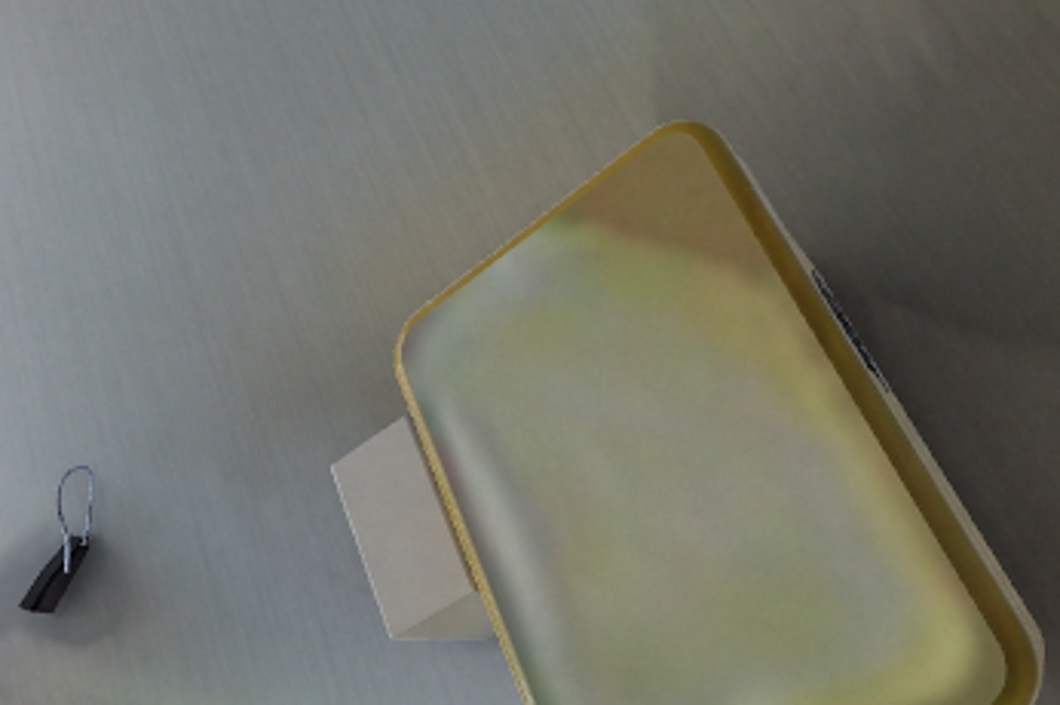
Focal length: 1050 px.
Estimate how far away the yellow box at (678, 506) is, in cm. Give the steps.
Real span ≈ 14.6 cm
Edges: (484, 603), (891, 400)
Apparent span = √((891 − 484)² + (603 − 400)²) = 455 px
Distance from the camera = focal length × real span / apparent span = 1050 × 14.6 / 455 = 33.7 cm
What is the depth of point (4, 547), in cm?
73.5
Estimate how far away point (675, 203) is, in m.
0.35
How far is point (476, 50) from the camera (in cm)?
61.2
